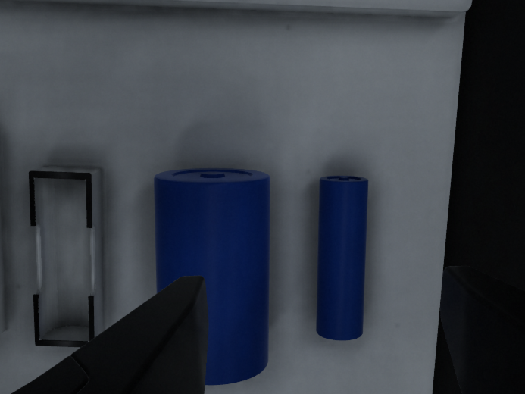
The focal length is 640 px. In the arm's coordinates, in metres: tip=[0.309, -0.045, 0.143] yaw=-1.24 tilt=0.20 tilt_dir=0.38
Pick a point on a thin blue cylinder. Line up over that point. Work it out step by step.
Thin blue cylinder: pixel (348, 259)
Spot straight below the gripper: (302, 207)
Error right in the image: about 0.013 m
Error up in the image: about -0.014 m
Image right, in the arm's axes = (cos(yaw), sin(yaw)) = (cos(-1.24), sin(-1.24)) = (0.325, -0.946)
Image up, in the arm's axes = (-sin(yaw), cos(yaw)) = (0.946, 0.325)
Move = error right * image right + error up * image up = 0.013 * (0.325, -0.946) + (-0.014) * (0.946, 0.325) = (-0.009, -0.017) m
Target = tip + move = (0.309, -0.045) + (-0.009, -0.017) = (0.300, -0.062) m
Distance to move = sqrt((-0.009)^2 + (-0.017)^2) = 0.019 m
Lined up before the move (within 0.02 m)? 0.019 < 0.02, so yes
